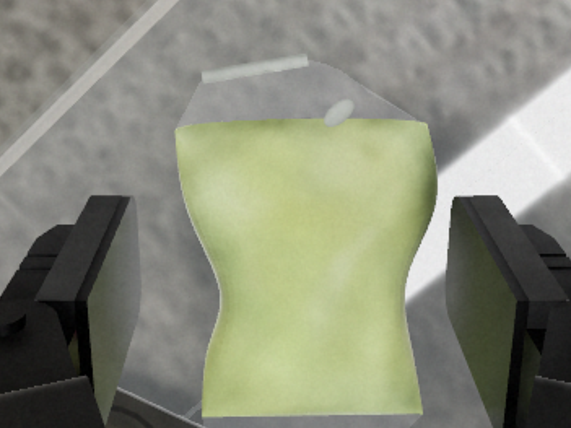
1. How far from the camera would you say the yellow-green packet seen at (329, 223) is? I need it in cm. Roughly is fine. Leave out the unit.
14
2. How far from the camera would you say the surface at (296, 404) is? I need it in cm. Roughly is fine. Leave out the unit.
15
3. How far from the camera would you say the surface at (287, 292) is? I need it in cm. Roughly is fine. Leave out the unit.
14
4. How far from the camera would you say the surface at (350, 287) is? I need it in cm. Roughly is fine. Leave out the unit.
14
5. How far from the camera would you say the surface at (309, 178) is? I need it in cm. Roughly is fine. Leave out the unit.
14
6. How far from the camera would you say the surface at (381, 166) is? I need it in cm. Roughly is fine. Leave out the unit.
14
